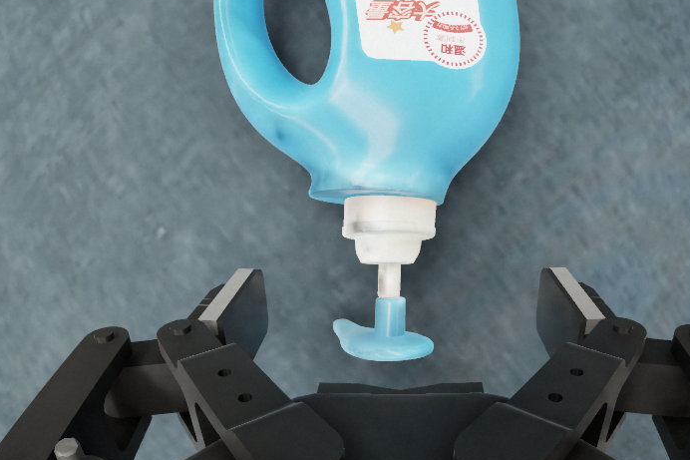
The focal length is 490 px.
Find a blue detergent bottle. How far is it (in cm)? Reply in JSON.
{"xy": [435, 103], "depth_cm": 17.2}
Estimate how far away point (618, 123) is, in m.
0.24
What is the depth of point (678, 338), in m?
0.10
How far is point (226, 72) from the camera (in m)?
0.19
